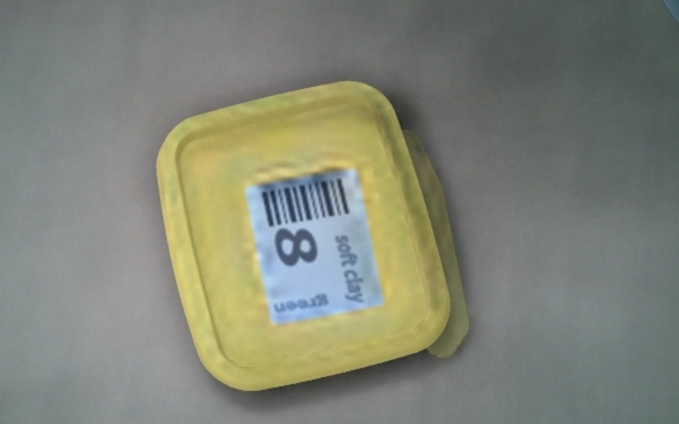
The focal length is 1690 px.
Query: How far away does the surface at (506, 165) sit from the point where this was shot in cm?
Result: 50.7 centimeters or so.
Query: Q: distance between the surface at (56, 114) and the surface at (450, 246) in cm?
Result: Somewhere around 13.1 centimeters.
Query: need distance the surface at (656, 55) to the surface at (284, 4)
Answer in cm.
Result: Around 11.8 centimeters, point to point.
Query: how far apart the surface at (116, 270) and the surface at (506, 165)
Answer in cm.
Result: I'd say 12.0 centimeters.
